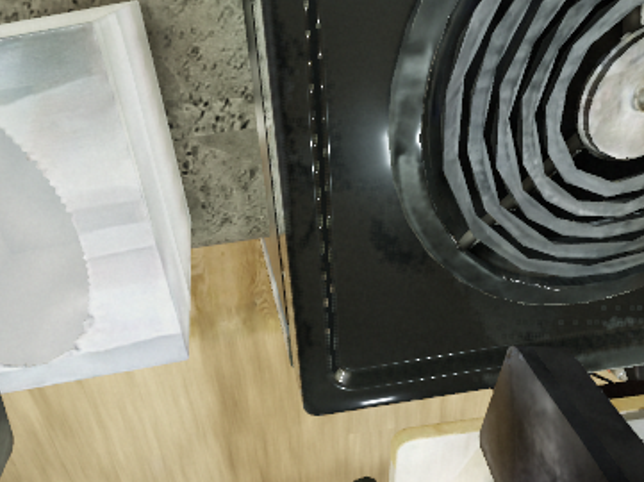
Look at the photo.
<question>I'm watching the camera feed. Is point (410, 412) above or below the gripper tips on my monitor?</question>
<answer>Point (410, 412) appears below the gripper tips in the 2D image.</answer>
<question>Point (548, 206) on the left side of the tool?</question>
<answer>No</answer>
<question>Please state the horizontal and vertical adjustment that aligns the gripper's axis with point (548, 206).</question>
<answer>Aligning the claw with point (548, 206) in the end effector's frame takes 17.3 centimeters to the right and 6.0 centimeters down.</answer>
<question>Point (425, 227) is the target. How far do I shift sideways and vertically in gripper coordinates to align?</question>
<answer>Shift 8.9 centimeters to the right and 5.5 centimeters down.</answer>
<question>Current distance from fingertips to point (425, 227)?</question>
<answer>Estimated at 19.5 centimeters.</answer>
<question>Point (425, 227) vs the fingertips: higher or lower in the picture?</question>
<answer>In the picture, point (425, 227) appears higher than the fingertips.</answer>
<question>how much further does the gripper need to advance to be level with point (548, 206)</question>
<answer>Estimated 20.5 centimeters.</answer>
